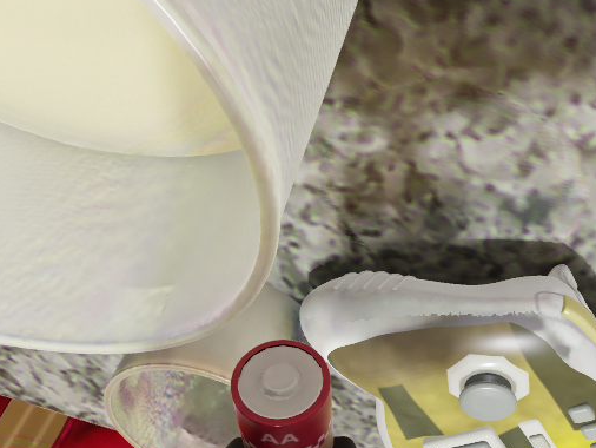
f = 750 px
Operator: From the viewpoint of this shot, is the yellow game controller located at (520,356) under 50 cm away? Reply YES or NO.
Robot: YES.
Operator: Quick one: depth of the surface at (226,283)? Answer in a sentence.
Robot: In camera coordinates, the surface at (226,283) has a depth of 15.1 cm.
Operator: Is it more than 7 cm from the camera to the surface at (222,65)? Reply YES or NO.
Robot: YES.
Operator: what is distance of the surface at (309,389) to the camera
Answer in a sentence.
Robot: The camera is separated from the surface at (309,389) by 10.4 cm.
